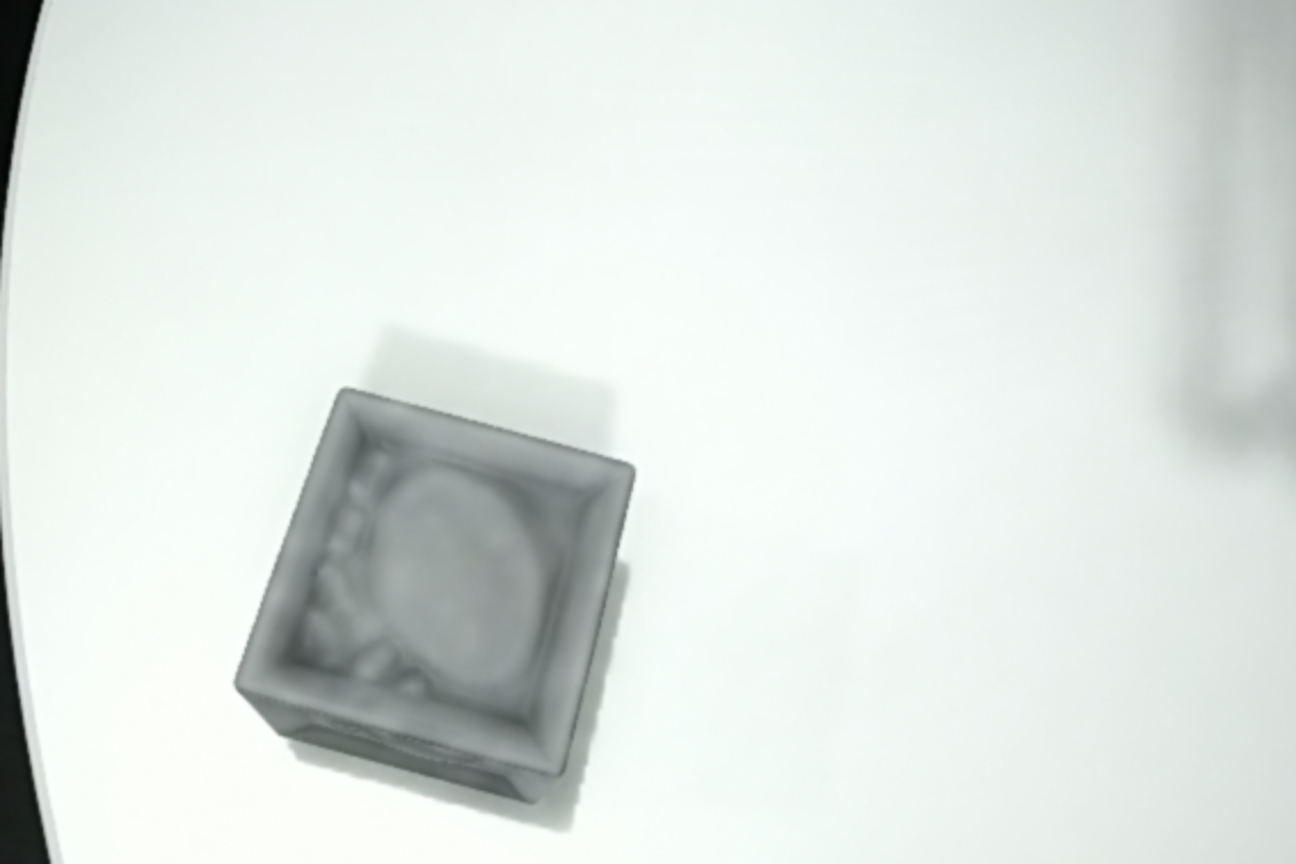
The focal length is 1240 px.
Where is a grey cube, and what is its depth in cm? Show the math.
Location: (494, 602)
Endpoints: (279, 551), (596, 638)
Span in the image = sqrt((596 - 279)**2 + (638 - 551)**2) = 329 px
Actual span ~ 5.4 cm
Depth = focal length * actual span / span in the image = 1240 * 5.4 / 329 = 20.4 cm
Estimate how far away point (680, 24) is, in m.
0.326
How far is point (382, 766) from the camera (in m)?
0.243
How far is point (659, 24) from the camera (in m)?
0.325
